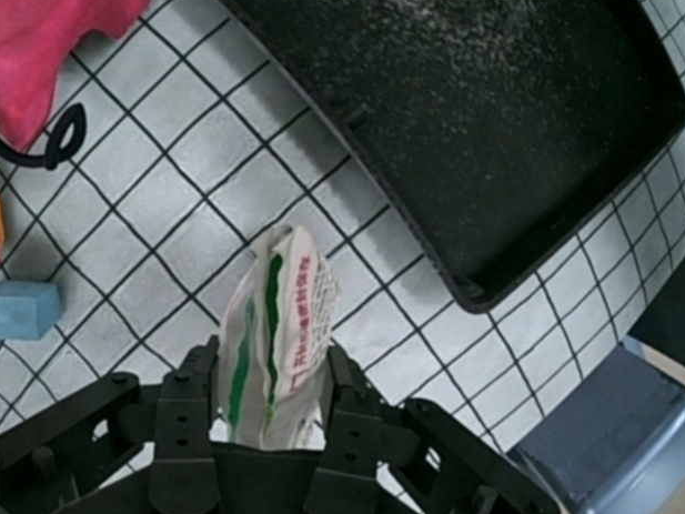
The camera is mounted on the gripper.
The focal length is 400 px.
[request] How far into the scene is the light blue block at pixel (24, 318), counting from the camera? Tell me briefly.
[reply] Its depth is about 16.9 cm.
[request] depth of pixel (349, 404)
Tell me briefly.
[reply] Roughly 10.7 cm.
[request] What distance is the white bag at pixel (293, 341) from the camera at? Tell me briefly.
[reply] About 9.9 cm.
